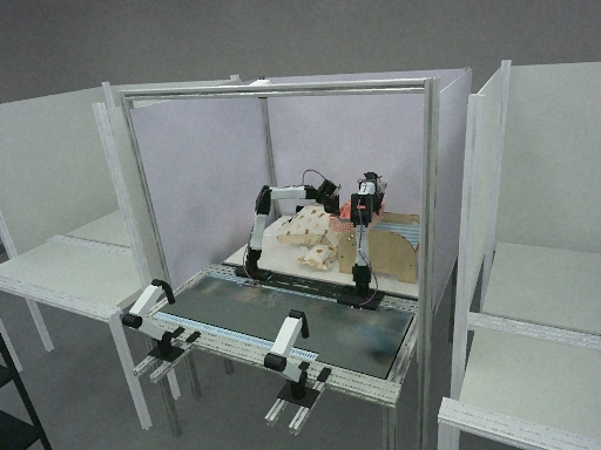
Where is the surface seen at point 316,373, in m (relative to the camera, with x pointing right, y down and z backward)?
(0.058, 0.547, -1.618)

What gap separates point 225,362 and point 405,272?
51.24 inches

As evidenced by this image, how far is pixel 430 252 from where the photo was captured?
151.3cm

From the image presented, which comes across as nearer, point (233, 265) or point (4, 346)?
point (4, 346)

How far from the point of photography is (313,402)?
1487 mm

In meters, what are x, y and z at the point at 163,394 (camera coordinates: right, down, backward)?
(-0.689, 0.855, -2.215)

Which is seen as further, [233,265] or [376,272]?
[233,265]

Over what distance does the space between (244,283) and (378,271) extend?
0.684 m

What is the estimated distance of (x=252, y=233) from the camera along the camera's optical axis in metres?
2.220

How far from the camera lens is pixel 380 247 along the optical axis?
2114 mm

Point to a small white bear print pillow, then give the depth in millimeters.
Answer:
[326, 256], 2356 millimeters

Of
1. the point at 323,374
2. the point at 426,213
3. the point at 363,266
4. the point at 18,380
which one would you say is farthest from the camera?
the point at 18,380

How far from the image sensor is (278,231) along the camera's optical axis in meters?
2.828

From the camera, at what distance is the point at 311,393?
152.0cm

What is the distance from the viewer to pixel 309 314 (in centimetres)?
195.2

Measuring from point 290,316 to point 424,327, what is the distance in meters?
0.557

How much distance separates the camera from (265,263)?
2448 mm

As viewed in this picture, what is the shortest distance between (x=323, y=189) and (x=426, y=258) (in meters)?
0.796
